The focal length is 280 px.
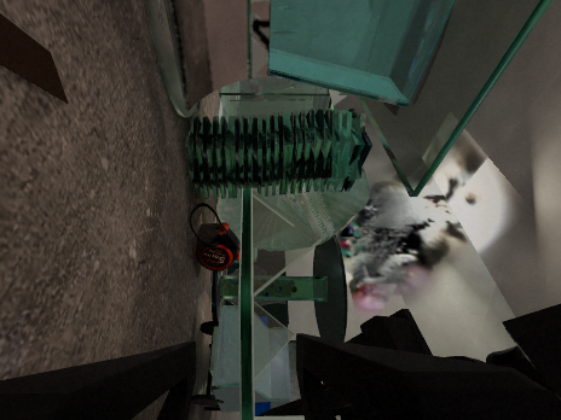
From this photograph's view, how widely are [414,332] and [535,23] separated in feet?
0.765

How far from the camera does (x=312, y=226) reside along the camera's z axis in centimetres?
54.5

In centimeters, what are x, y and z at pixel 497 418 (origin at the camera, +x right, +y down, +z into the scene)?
(2.7, 2.6, 3.7)

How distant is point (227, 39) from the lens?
28.4 centimetres

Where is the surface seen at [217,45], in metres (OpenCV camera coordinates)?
(-0.069, -0.173, 0.287)

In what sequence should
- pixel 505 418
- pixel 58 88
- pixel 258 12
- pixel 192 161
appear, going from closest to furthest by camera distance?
pixel 505 418, pixel 58 88, pixel 258 12, pixel 192 161

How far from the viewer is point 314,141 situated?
1.239 feet

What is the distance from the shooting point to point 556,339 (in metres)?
0.122

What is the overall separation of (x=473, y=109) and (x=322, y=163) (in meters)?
0.162

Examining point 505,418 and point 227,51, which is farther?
point 227,51

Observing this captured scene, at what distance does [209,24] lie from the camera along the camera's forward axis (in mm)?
273

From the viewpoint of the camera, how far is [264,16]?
0.900 feet

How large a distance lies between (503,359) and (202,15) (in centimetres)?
39.5

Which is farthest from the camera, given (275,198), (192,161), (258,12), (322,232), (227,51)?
(275,198)

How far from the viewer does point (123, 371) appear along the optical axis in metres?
0.048

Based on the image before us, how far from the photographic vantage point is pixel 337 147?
37.3 cm

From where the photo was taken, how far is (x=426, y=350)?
171 millimetres

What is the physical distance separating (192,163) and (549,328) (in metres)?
0.350

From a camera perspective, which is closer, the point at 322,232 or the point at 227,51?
the point at 227,51

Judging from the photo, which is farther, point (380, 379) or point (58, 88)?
point (58, 88)

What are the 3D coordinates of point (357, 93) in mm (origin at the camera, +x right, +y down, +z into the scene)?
(89, -140, 348)

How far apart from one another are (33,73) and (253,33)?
232mm

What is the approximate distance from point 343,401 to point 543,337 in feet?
0.285
